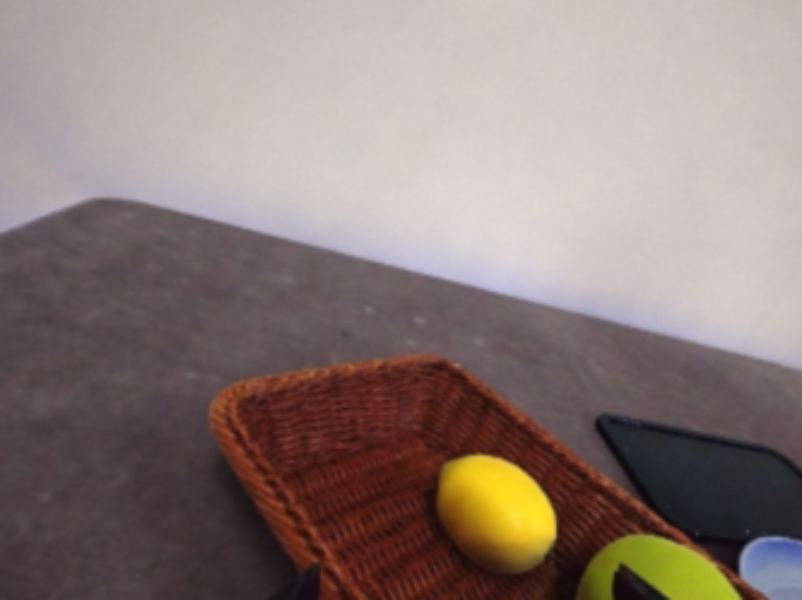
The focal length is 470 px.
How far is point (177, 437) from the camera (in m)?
0.308
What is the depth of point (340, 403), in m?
0.325
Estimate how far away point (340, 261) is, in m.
0.715
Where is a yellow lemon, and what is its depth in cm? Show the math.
Pixel: (504, 497)
Endpoints: (438, 514), (553, 514)
Size in the image = 553 - 438 = 115 px
Real size ≈ 6.5 cm
Depth = focal length · real size / size in the image = 470 · 6.5 / 115 = 26.6 cm
